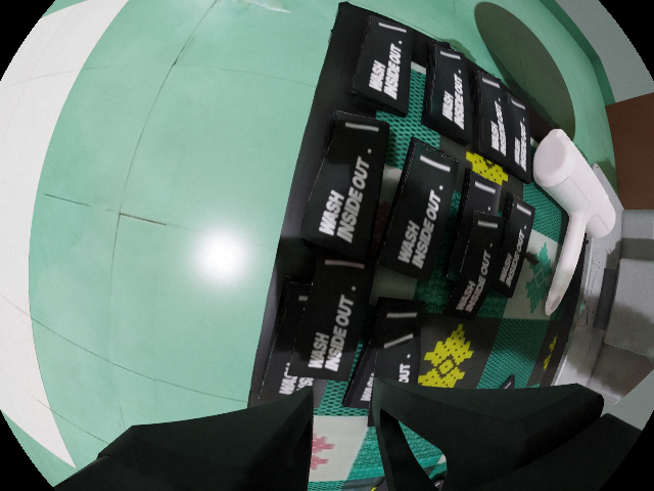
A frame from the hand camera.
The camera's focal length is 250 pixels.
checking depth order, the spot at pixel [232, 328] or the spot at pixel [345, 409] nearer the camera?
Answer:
The spot at pixel [345, 409].
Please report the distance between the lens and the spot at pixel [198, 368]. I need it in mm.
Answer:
Around 379 mm.
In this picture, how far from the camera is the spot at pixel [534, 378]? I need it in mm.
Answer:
Around 224 mm.
